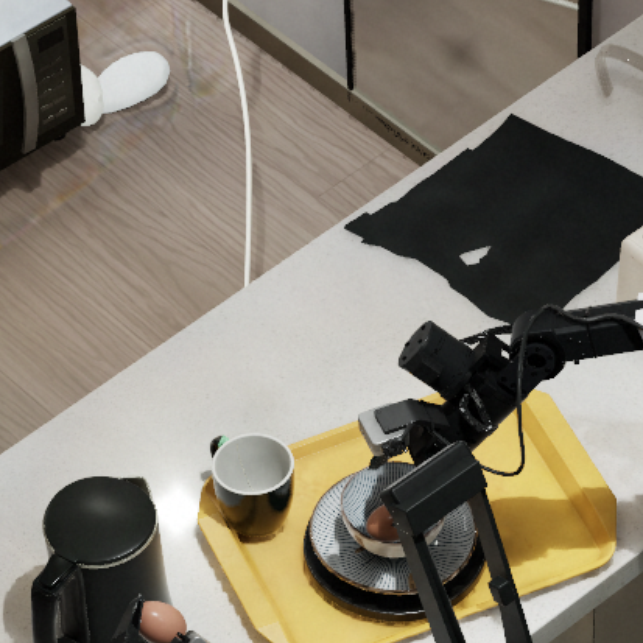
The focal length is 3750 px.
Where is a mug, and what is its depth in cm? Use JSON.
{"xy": [249, 514], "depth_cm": 412.4}
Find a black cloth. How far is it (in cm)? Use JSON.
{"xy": [533, 190], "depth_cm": 448.3}
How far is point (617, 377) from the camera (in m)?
4.275
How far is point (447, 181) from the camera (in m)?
4.511
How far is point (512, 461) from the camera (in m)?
4.205
